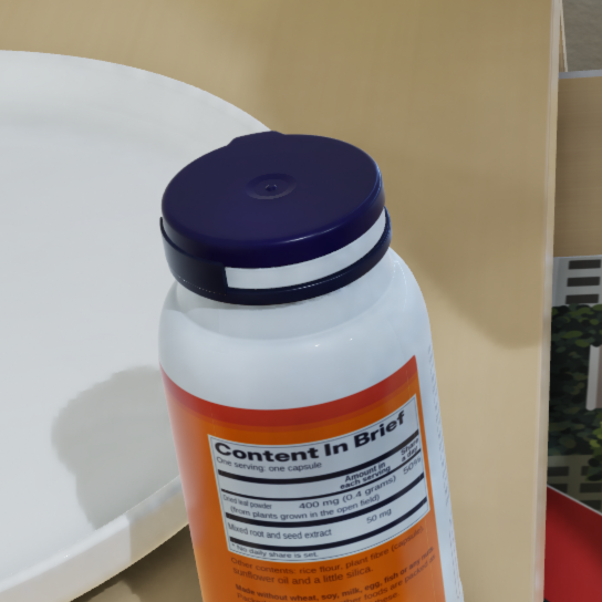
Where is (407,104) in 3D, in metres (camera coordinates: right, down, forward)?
(0.029, -0.053, 0.685)

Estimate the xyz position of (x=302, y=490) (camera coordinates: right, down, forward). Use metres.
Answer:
(0.000, 0.033, 0.447)

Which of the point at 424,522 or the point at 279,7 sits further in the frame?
the point at 279,7

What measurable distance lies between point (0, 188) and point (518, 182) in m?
0.134

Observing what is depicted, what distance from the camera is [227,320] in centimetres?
43.8

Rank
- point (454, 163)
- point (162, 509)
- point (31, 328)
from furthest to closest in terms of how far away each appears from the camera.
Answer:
point (454, 163) → point (31, 328) → point (162, 509)

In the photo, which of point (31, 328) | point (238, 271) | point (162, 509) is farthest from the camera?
point (31, 328)

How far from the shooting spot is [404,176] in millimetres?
652

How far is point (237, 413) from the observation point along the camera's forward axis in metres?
0.440

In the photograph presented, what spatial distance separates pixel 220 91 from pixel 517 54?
0.270 feet

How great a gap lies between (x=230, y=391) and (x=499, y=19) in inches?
12.03

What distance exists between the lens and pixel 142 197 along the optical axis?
0.648m

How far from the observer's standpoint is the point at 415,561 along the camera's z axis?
464 millimetres

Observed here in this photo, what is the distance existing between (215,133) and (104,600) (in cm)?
17.0

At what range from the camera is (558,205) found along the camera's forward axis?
702 millimetres

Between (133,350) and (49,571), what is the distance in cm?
10.0

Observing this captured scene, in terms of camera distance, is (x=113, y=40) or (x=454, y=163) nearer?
(x=454, y=163)

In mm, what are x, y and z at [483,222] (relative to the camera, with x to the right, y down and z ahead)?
(45, -19, 627)

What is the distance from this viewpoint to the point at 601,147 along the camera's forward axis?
0.726m

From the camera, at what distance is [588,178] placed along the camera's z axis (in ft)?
2.337

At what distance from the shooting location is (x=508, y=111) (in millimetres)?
674

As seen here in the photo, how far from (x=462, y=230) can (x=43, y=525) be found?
14.6 centimetres
